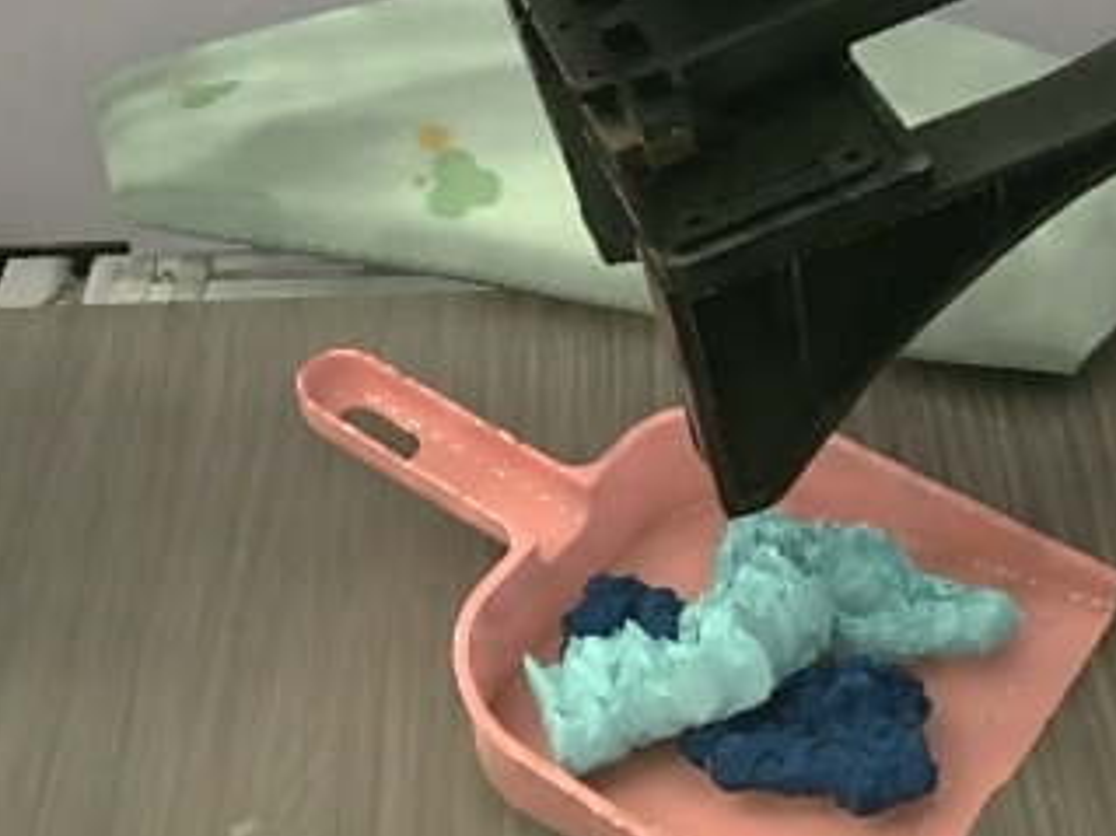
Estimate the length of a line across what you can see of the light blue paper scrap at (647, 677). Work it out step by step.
Physical span ≈ 7.5 cm
Endpoints: (546, 724), (829, 593)
Apparent span = √((829 - 546)² + (724 - 593)²) = 312 px
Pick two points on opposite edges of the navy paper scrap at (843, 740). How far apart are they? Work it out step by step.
Physical span ≈ 5.5 cm
Endpoints: (705, 772), (926, 721)
Apparent span = √((926 - 705)² + (772 - 721)²) = 227 px
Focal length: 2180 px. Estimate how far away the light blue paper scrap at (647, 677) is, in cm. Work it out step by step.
Distance = focal length × physical span / apparent span = 2180 × 7.5 / 312 = 52.4 cm
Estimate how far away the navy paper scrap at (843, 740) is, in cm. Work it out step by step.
Distance = focal length × physical span / apparent span = 2180 × 5.5 / 227 = 52.8 cm
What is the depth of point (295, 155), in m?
0.686
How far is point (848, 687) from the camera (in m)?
0.507
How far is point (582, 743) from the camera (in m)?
0.503
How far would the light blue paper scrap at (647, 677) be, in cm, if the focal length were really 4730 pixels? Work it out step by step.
Distance = focal length × physical span / apparent span = 4730 × 7.5 / 312 = 113.7 cm
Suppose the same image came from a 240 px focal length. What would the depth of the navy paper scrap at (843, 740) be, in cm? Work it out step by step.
Distance = focal length × physical span / apparent span = 240 × 5.5 / 227 = 5.8 cm
